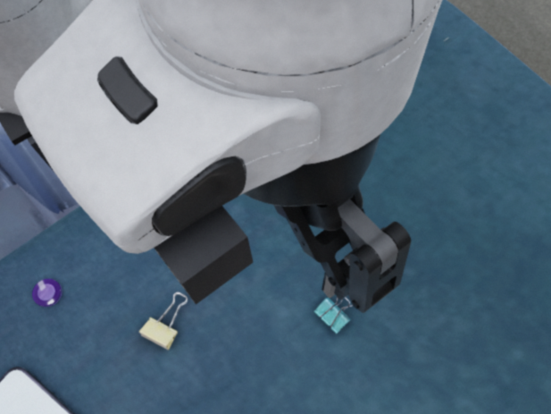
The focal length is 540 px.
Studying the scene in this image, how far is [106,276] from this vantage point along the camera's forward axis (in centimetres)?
56.5

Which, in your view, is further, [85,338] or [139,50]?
[85,338]

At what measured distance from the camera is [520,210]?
0.586m

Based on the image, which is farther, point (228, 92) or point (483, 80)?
point (483, 80)

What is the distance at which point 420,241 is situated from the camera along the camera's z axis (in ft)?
1.882

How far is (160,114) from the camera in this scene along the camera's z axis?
0.150 m

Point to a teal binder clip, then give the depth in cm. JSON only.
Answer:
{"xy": [329, 315], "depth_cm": 53.3}

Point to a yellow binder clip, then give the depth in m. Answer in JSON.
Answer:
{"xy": [151, 330], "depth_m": 0.528}

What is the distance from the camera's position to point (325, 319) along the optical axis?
0.535 m

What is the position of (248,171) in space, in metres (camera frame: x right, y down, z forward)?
(-0.008, -0.010, 0.161)

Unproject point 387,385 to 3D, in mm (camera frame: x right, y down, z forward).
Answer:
(109, 175, 513)

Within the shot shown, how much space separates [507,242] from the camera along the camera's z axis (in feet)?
1.874

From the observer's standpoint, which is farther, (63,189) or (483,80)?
(63,189)

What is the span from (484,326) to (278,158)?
17.70 inches

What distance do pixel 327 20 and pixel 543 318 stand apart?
1.678ft

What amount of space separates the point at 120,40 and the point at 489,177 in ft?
1.725

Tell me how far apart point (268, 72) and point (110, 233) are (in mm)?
61

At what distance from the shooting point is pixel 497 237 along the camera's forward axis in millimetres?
574

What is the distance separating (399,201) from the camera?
593mm
